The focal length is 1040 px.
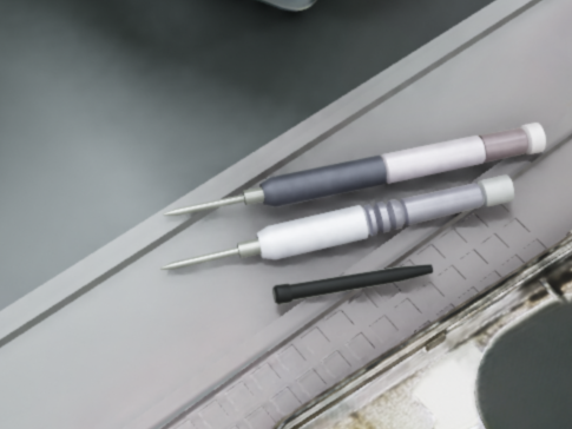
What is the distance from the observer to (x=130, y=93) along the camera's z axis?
27.7 cm

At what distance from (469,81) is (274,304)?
3.40 inches

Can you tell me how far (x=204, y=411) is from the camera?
0.231m

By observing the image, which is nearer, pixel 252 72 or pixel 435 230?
pixel 435 230

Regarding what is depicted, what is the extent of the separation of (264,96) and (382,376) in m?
0.086

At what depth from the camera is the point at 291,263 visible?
25.1 centimetres

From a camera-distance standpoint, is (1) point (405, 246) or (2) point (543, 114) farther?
(2) point (543, 114)

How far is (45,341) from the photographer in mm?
236

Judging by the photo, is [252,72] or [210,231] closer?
[210,231]

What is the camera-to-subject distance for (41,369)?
0.763 ft

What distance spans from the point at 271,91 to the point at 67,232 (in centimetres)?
6.8

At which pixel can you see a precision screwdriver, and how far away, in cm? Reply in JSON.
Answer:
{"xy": [296, 183], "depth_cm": 25.0}

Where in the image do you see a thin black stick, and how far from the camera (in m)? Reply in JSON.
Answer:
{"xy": [288, 291], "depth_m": 0.237}

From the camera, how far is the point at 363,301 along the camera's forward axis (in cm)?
24.8

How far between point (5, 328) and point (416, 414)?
0.094 m

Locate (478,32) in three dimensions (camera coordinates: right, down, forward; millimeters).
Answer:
(53, -50, 287)

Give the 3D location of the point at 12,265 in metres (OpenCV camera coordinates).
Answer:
(-0.066, 0.012, 0.248)

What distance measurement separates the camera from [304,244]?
245 mm

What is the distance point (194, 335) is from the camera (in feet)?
0.786
